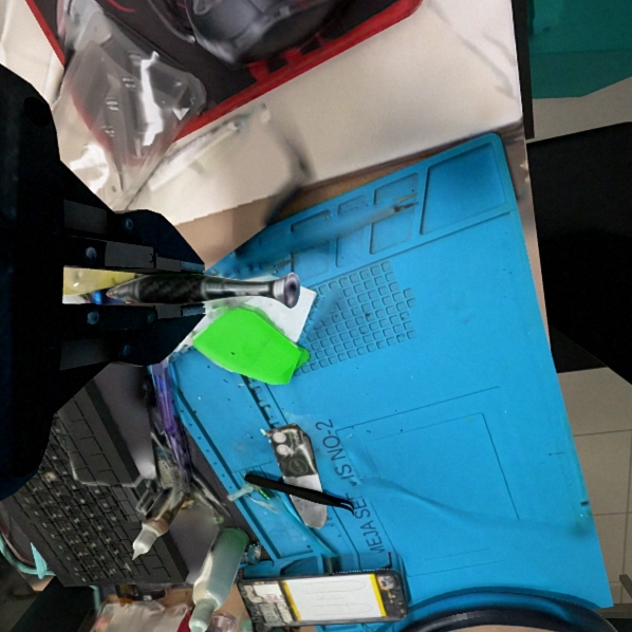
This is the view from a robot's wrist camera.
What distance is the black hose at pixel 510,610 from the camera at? The camera is 304 millimetres from the black hose at pixel 510,610.
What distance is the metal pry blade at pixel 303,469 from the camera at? The camera is 294 millimetres from the metal pry blade at pixel 303,469.
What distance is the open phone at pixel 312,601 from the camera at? The camera is 348 millimetres from the open phone at pixel 312,601.
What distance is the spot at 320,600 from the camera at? The camera is 346 millimetres from the spot at 320,600.
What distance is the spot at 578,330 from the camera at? The camera is 505 millimetres from the spot at 578,330.
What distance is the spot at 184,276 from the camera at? The camera is 149 millimetres from the spot at 184,276.
